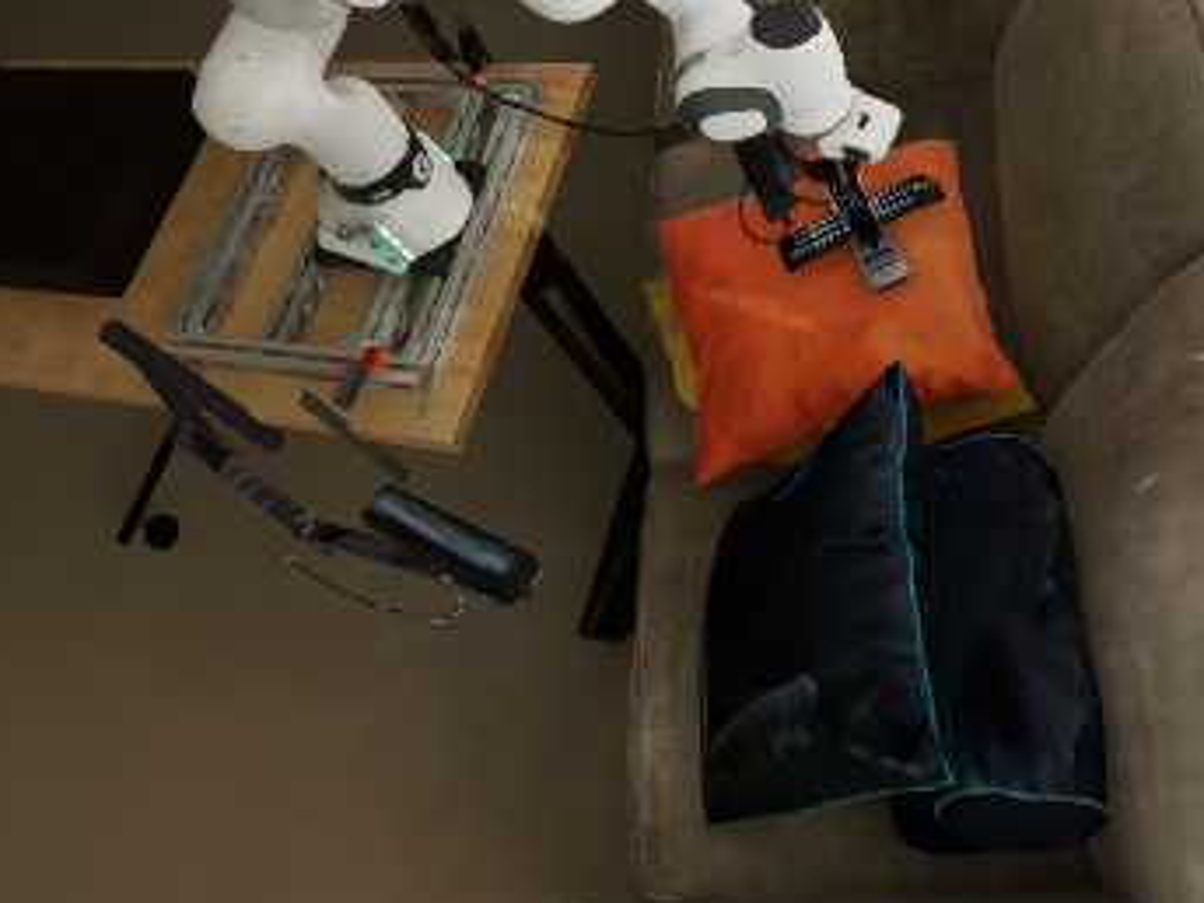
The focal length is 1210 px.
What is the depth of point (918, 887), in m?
1.335
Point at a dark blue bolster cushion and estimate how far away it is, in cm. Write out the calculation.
Location: (1013, 691)
Edge pixels: (999, 434), (999, 849)
Apparent span = 849 − 434 = 415 px
Actual span ≈ 40.6 cm
Distance from the camera = focal length × actual span / apparent span = 1210 × 40.6 / 415 = 118.4 cm
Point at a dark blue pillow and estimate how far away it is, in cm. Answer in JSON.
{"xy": [841, 530], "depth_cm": 122.4}
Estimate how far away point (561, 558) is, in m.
2.227
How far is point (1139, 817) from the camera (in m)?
1.069
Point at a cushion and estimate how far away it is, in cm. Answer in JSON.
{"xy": [1160, 40], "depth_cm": 128.4}
